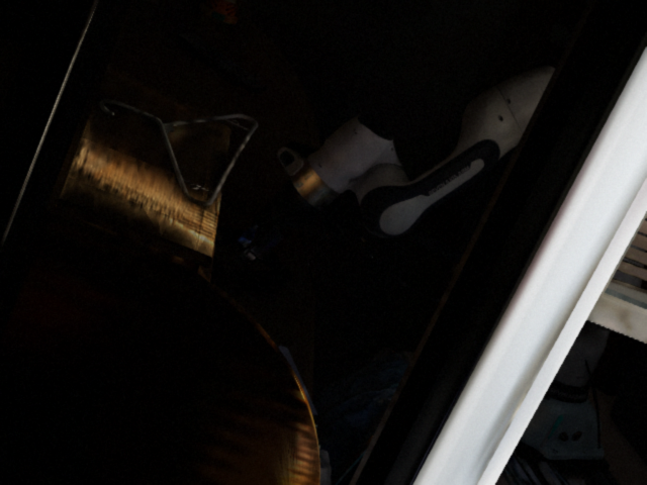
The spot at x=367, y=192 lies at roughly 3.06 metres from the camera.
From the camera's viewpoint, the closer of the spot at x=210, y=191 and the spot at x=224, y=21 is the spot at x=210, y=191.
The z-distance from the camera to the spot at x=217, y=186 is 2.71 metres.
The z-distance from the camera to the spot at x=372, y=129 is 3.04 metres.
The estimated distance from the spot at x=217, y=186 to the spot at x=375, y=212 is 0.40 metres.
